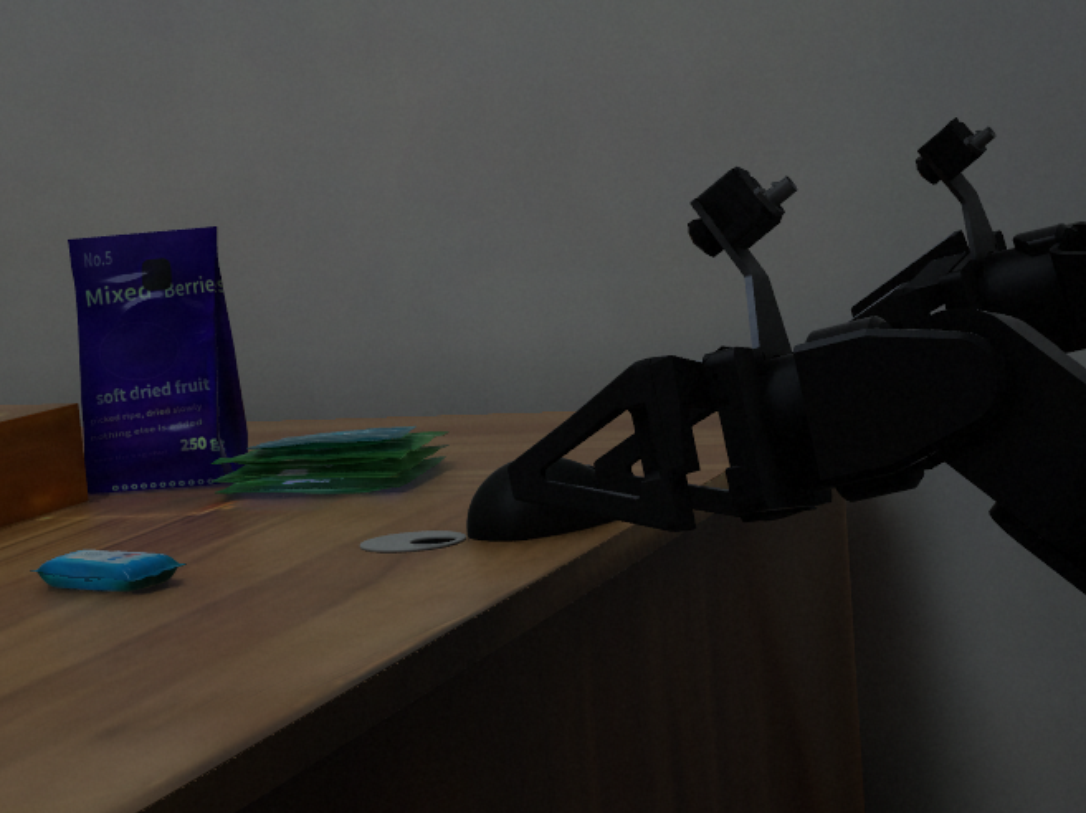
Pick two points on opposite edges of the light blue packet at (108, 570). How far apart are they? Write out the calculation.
Physical span: about 9.3 cm
Opposite edges: (30, 570), (175, 570)
Span in the image = 175 - 30 = 145 px
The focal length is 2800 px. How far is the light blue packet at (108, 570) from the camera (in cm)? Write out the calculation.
Depth = focal length * physical span / span in the image = 2800 * 9.3 / 145 = 179.6 cm
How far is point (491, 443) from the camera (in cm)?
227.7
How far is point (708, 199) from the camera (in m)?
1.131
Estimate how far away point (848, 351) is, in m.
1.089
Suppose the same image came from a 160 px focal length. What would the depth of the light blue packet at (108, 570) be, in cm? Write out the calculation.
Depth = focal length * physical span / span in the image = 160 * 9.3 / 145 = 10.3 cm
